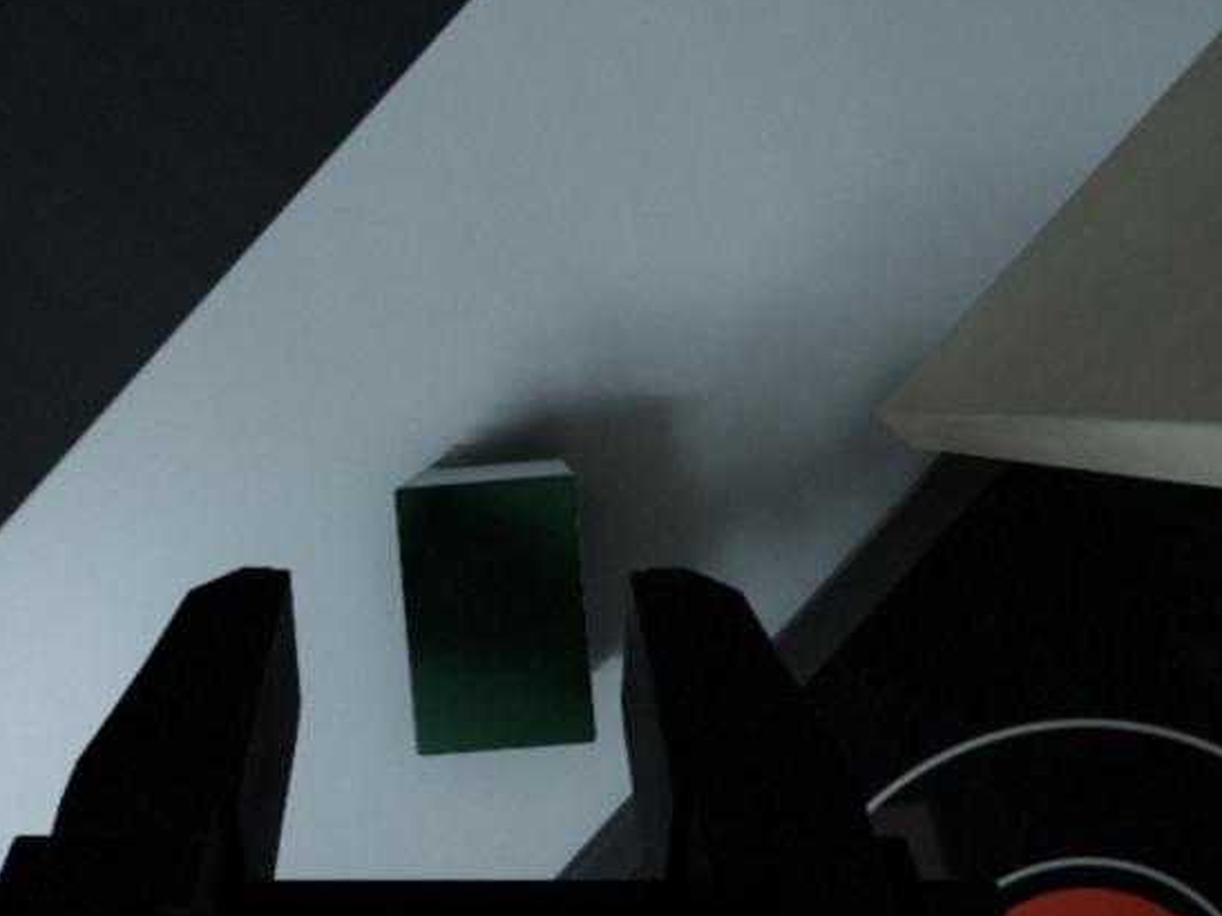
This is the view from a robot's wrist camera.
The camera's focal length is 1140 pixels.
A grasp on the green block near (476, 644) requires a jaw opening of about 1 inch.
